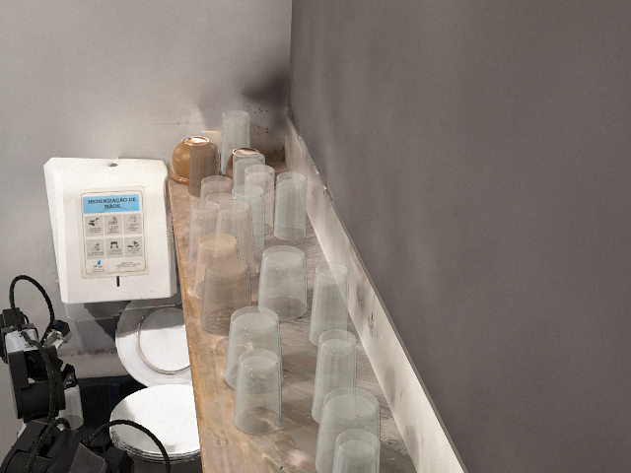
Can you tell how far the glass at (294, 211) is from the camera?
(A) 2.00 m (B) 1.30 m
(A) 2.00 m
How far do you reckon the white dispenser at (96, 228) is from the glass at (294, 211)?
(A) 2.13 m (B) 1.06 m (C) 4.27 m (D) 0.53 m
(D) 0.53 m
Which is further off, the spot at pixel (89, 424) or the spot at pixel (33, 328)?
(A) the spot at pixel (89, 424) (B) the spot at pixel (33, 328)
(A) the spot at pixel (89, 424)
Next, the distance between the spot at pixel (122, 462) and the spot at pixel (135, 272).
(A) 1.32 m (B) 0.82 m (C) 0.52 m
(C) 0.52 m
is the spot at pixel (67, 273) closer than 1.3 m to the camera
(A) Yes (B) No
(B) No
How far off is the white dispenser at (96, 228) from whoever took this picture?
(A) 1.10 m (B) 2.26 m (C) 4.63 m
(B) 2.26 m
Of the spot at pixel (122, 462) and the spot at pixel (88, 237), which sits deeper in the scene?
(A) the spot at pixel (88, 237) (B) the spot at pixel (122, 462)
(A) the spot at pixel (88, 237)
Let me know whether the spot at pixel (111, 196) is farther from the camera than 4 m.
(A) No (B) Yes
(A) No
